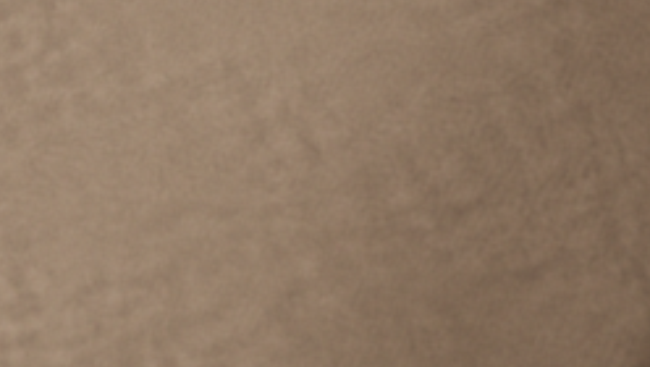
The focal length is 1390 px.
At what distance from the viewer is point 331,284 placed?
28.9 centimetres

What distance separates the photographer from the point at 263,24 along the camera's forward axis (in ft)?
1.074

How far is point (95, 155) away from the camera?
1.061 ft

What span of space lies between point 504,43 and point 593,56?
20 mm

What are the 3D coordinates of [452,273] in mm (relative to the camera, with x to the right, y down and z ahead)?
(25, 18, 282)

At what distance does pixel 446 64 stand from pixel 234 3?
0.187 ft

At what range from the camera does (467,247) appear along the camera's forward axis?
11.17 inches

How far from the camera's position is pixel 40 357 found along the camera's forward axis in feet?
0.986

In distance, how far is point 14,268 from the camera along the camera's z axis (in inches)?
12.37

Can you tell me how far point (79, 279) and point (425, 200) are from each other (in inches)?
3.11

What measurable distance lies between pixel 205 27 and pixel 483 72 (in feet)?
0.229

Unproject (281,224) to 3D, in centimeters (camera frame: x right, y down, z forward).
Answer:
(-0.9, 0.9, 29.9)

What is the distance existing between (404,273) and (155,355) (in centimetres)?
5.5

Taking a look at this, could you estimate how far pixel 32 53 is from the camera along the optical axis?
1.126 feet

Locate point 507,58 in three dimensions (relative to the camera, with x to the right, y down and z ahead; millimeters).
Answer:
(39, -26, 304)

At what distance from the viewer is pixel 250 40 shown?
326mm

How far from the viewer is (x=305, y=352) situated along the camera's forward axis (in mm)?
283
